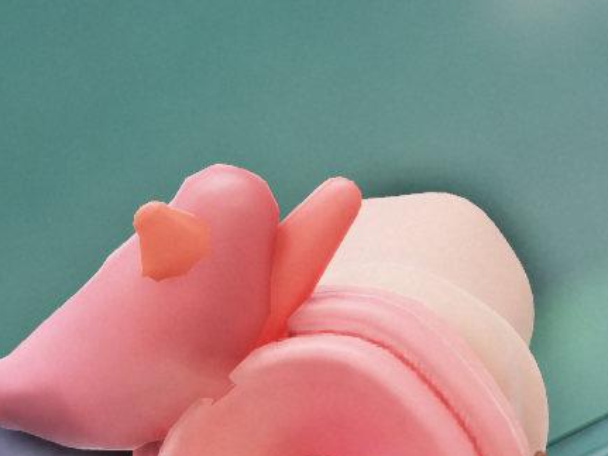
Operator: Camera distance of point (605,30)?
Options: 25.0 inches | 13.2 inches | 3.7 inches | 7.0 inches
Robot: 7.0 inches
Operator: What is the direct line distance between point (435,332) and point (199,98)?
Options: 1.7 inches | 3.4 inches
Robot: 3.4 inches
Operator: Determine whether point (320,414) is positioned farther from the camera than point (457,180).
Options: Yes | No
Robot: No
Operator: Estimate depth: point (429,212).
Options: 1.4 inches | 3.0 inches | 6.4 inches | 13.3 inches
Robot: 6.4 inches
